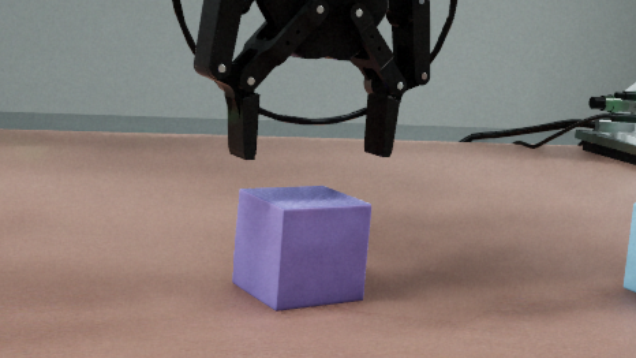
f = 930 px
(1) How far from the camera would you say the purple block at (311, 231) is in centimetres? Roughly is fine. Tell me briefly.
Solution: Roughly 54 cm from the viewpoint.
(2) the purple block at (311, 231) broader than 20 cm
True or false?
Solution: False
